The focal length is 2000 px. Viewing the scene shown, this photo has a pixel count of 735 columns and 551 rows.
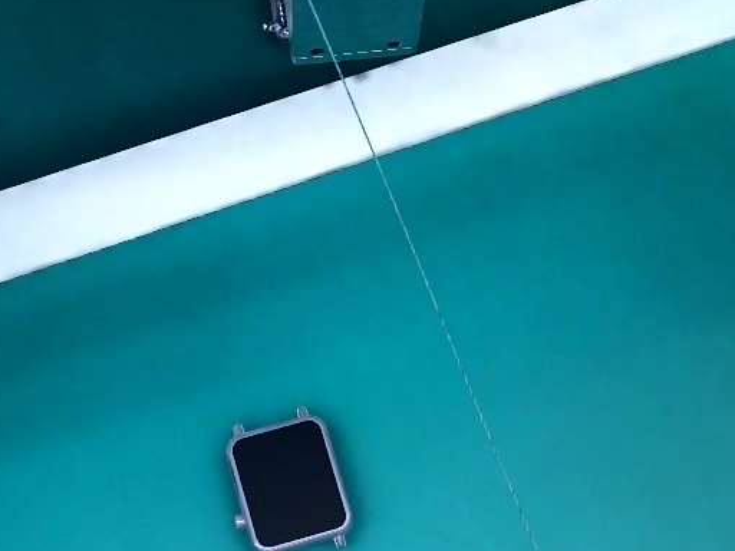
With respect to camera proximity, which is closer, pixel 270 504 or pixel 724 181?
pixel 270 504

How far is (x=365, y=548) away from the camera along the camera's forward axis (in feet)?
2.51

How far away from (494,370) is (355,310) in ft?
0.20

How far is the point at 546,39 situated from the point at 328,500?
215 mm

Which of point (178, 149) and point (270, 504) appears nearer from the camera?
point (270, 504)

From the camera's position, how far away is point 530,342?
792 mm

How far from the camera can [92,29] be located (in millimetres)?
829

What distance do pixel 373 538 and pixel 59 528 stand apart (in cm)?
12.0

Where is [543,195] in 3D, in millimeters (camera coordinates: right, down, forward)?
(71, -32, 811)

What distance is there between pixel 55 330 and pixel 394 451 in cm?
14.2

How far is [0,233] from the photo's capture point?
0.80m

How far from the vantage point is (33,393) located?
77.9 cm

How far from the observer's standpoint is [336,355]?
788 mm

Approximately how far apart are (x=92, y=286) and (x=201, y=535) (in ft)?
0.36

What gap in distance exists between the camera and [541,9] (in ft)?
2.75

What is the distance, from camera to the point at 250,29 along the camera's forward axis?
0.83 metres

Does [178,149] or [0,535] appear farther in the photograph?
[178,149]

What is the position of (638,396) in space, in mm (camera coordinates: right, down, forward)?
(106, 48, 786)

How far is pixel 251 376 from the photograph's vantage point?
784 mm

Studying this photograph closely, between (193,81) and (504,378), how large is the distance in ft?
0.58

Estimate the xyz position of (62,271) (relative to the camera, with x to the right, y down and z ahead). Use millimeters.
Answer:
(-121, -1, 794)
